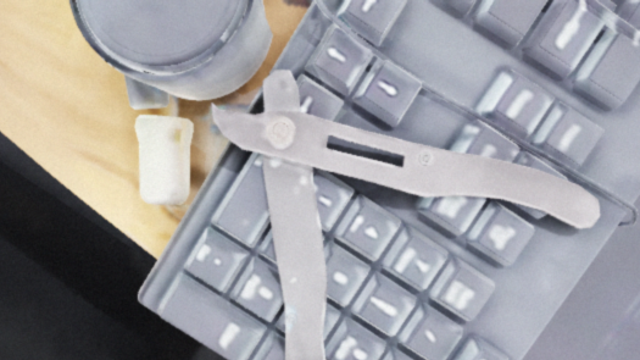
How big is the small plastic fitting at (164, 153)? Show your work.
Real size ≈ 3.1 cm
Opposite edges: (164, 116), (164, 204)
Size in the image = 204 − 116 = 88 px
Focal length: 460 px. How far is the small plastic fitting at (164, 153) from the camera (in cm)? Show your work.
Distance from the camera = focal length × real size ÷ size in the image = 460 × 3.1 ÷ 88 = 16.2 cm
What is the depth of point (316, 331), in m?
0.154
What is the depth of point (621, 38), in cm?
14.3
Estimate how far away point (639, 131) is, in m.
0.149
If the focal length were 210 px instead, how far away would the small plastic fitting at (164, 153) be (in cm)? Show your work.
Distance from the camera = focal length × real size ÷ size in the image = 210 × 3.1 ÷ 88 = 7.4 cm
